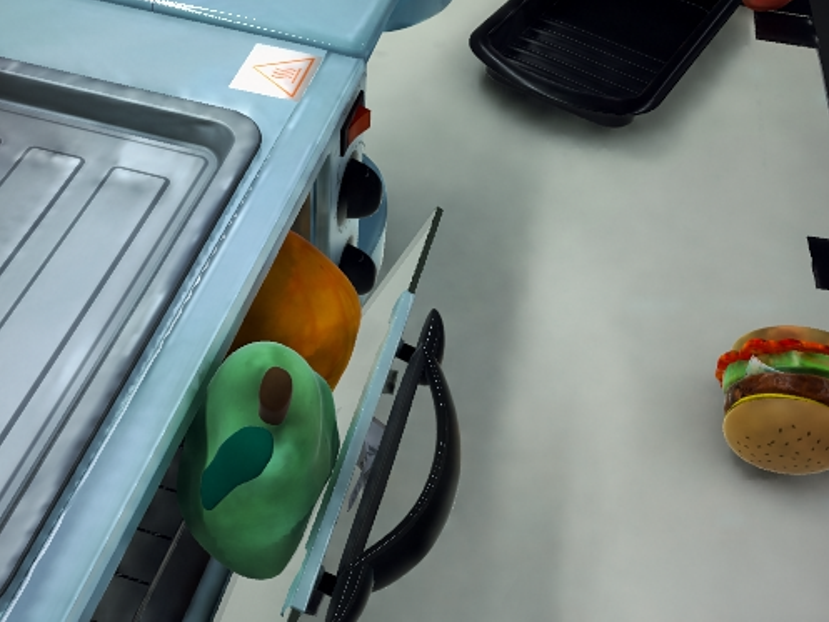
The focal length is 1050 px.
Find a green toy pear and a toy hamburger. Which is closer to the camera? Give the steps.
Green toy pear: pixel (256, 434), depth: about 31.0 cm
Toy hamburger: pixel (804, 392), depth: about 52.8 cm
Comparison: 31.0 < 52.8
Closer: green toy pear
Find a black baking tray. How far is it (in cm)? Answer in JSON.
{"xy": [636, 14], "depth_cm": 89.3}
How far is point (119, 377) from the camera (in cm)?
32.8
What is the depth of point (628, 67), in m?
0.83
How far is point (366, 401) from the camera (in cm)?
36.6
